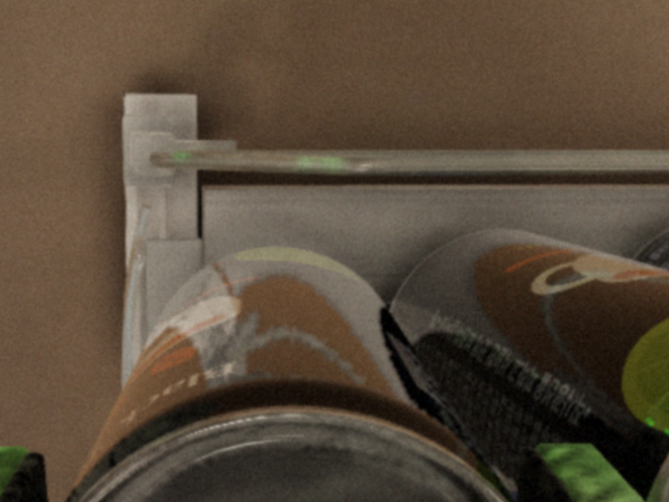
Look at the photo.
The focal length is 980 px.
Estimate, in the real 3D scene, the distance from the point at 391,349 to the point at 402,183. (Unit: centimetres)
11.3 cm

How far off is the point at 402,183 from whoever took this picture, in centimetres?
23.5 cm

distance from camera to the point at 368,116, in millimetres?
231 mm

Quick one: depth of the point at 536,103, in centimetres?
23.9 cm

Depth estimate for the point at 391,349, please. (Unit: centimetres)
12.6 cm

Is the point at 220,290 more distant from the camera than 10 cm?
yes

